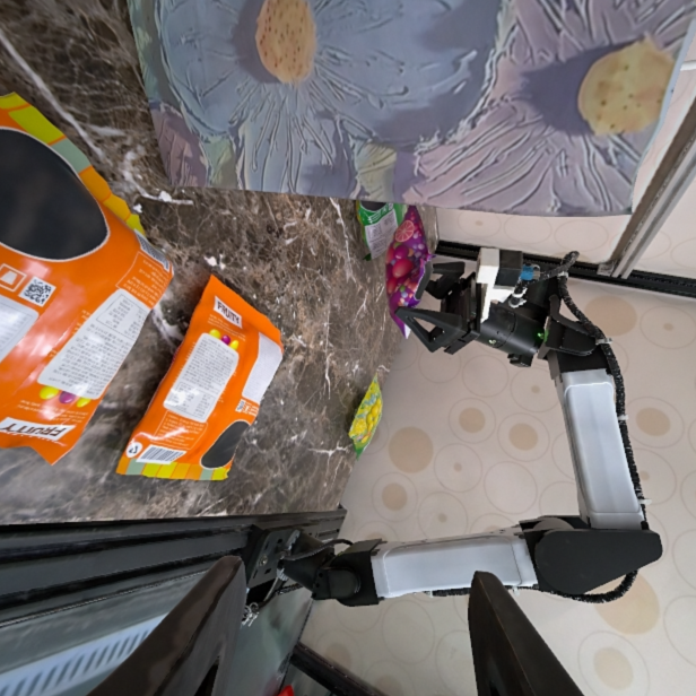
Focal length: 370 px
The photo places the purple snack bag at (x=410, y=283) at a depth of 452 mm.
The distance from the camera to the orange snack bag at (x=220, y=339) comes out to 302 mm.
The z-distance from the camera to the spot at pixel (x=625, y=650) is 645 mm.
Measured from the camera, the spot at pixel (x=579, y=654) is 660 mm away.
Between the spot at pixel (x=90, y=367) and the spot at pixel (x=107, y=629), the object deeper in the scene is the spot at pixel (x=107, y=629).
The distance between the lens and the spot at pixel (x=19, y=484) is 229 mm.
